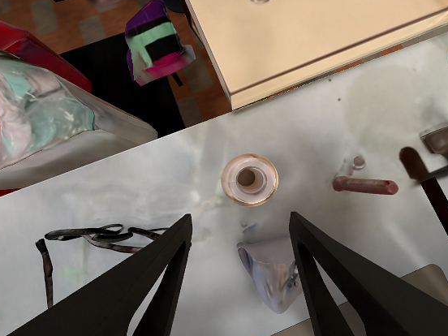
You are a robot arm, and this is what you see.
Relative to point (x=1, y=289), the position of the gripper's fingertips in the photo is higher.
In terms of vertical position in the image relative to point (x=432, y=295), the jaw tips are further up.
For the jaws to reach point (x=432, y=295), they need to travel 21.9 centimetres right, 14.5 centimetres down and 3.8 centimetres forward.
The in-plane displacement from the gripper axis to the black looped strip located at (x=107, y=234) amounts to 12.6 centimetres left and 5.7 centimetres down.
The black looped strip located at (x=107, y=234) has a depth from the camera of 16.8 centimetres.
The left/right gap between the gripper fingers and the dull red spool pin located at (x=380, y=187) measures 12.1 centimetres right.
